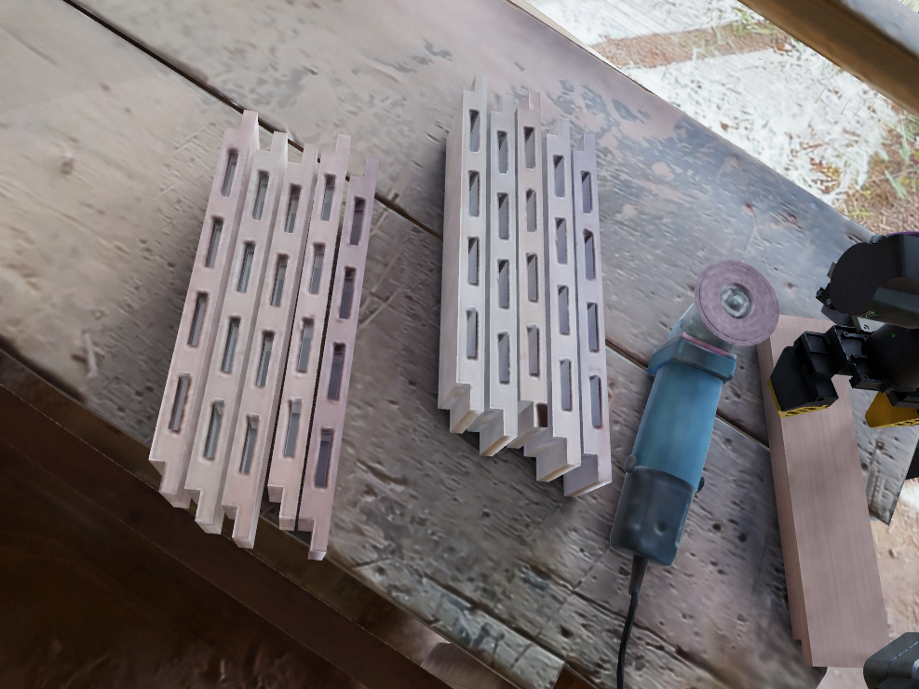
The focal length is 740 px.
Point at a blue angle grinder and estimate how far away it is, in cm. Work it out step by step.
Position in the image: (689, 371)
Edges: (621, 553), (747, 264)
Apparent size = √((747 − 621)² + (553 − 264)²) = 315 px
Real size ≈ 28.3 cm
Distance = focal length × real size ÷ apparent size = 740 × 28.3 ÷ 315 = 66.5 cm
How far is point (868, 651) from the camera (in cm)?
64.7
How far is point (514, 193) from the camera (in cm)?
67.2
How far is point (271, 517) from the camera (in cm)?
60.8
